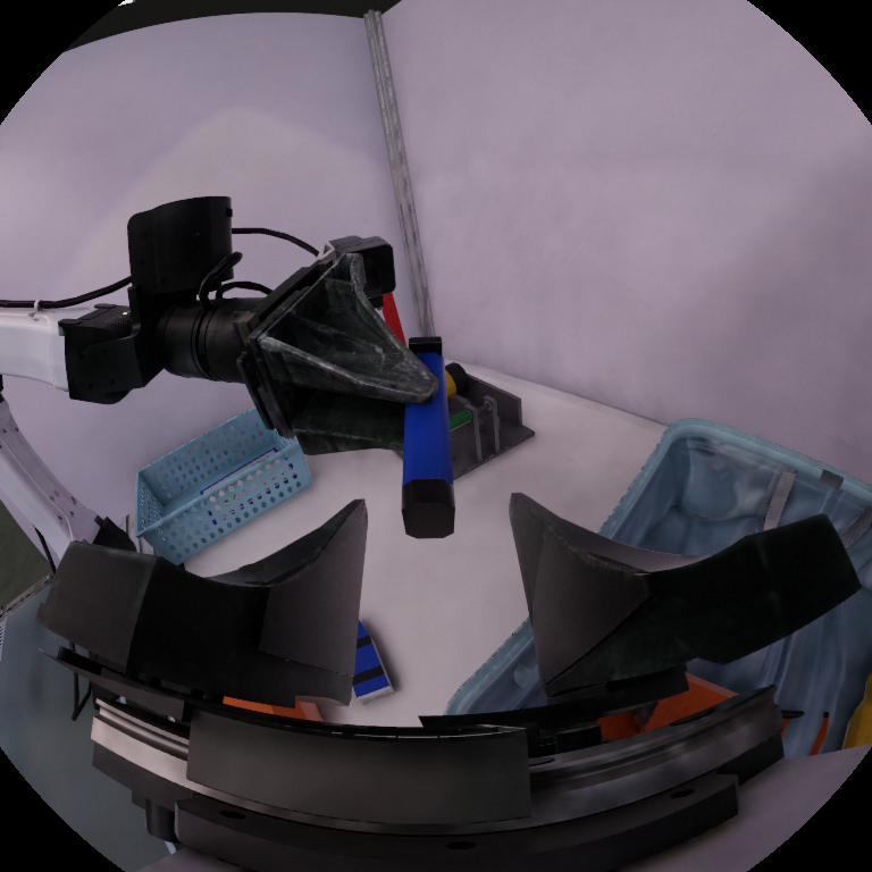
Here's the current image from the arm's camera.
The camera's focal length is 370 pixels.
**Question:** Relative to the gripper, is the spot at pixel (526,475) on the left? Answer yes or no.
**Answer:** no

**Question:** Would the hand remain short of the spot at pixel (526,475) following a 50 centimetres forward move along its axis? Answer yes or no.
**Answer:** no

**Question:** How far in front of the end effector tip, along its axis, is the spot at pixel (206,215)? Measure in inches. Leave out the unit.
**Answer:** 5.3

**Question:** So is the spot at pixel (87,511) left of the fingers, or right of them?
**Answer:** left

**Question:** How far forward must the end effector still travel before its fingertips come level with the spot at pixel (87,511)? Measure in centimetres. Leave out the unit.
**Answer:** 5.8

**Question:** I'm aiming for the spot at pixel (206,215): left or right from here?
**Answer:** left

